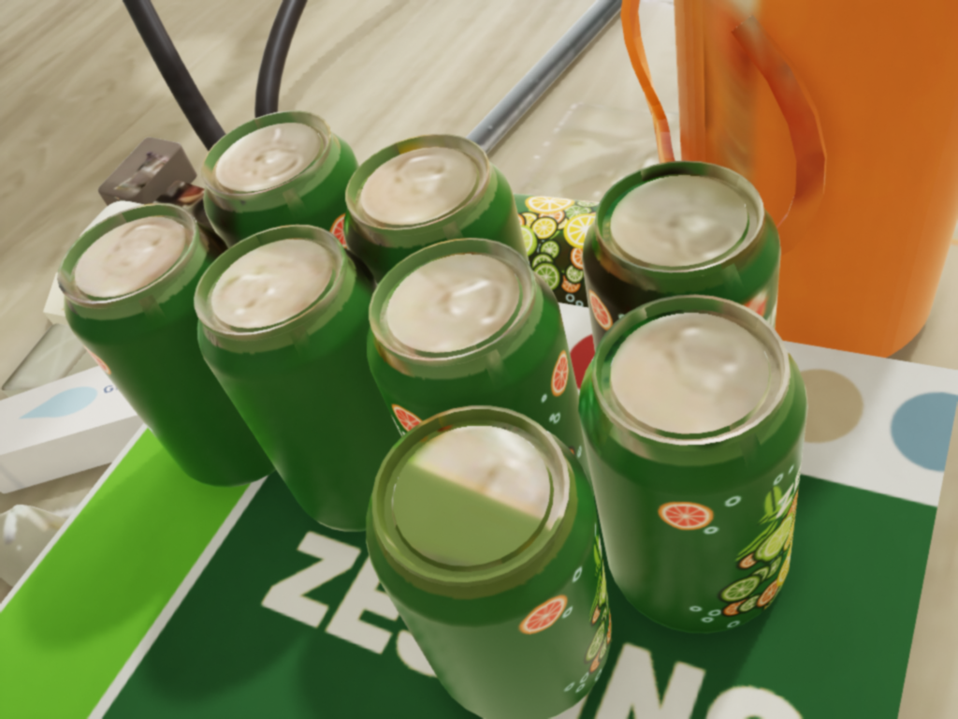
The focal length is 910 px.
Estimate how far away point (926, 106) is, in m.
0.317
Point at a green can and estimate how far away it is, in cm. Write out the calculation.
Position in the image: (506, 506)
Edges: (379, 580), (601, 549)
Span in the image = sqrt((601 - 379)^2 + (580 - 549)^2) = 224 px
Actual span: about 6.3 cm
Distance = focal length * actual span / span in the image = 910 * 6.3 / 224 = 25.6 cm
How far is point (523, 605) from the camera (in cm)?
23.7
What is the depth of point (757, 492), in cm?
25.2
